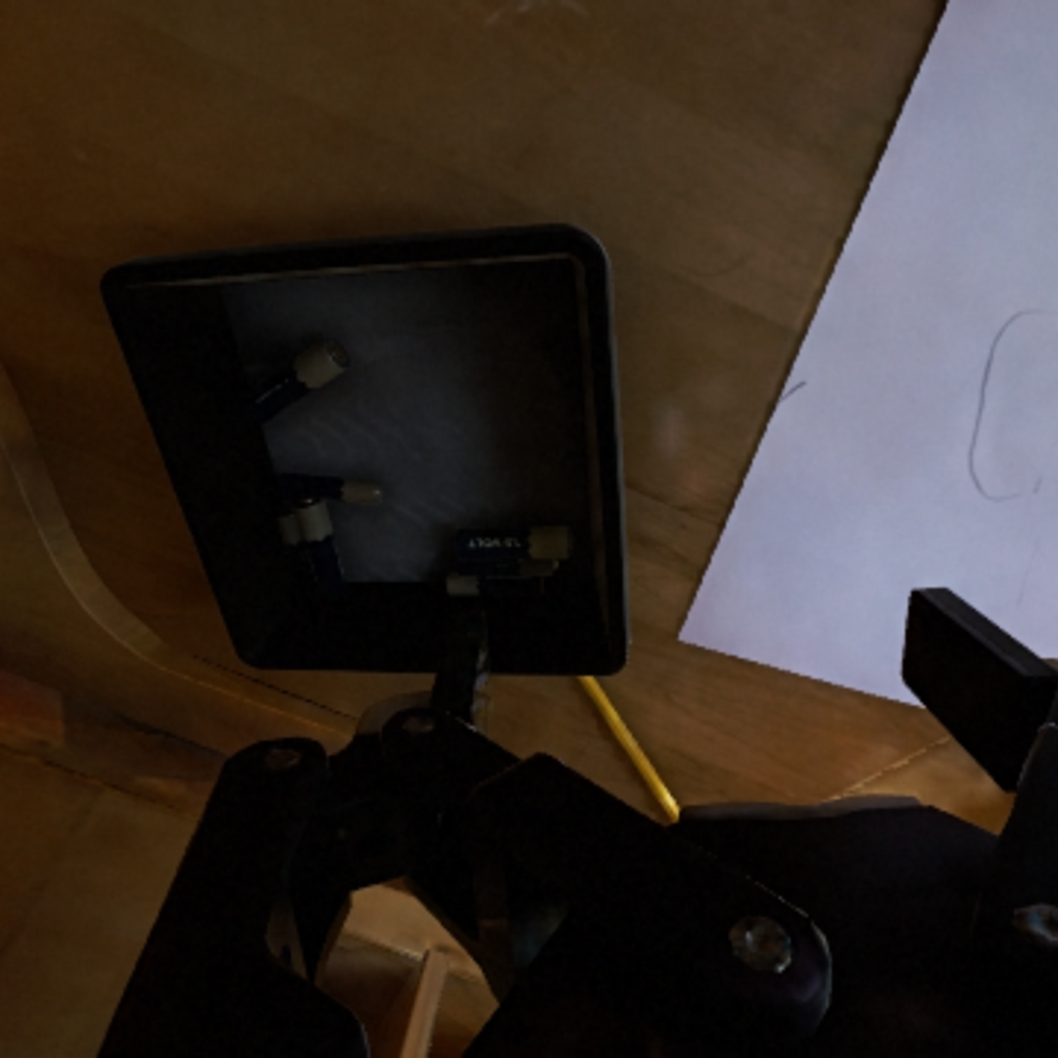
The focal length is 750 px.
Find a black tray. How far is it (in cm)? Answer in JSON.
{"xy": [442, 368], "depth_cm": 29.7}
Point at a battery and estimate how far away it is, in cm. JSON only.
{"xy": [268, 404], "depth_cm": 30.0}
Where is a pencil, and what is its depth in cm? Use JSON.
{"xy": [659, 792], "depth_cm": 39.2}
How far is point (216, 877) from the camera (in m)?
0.083
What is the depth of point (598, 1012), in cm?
6.9
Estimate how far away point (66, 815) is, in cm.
20.1
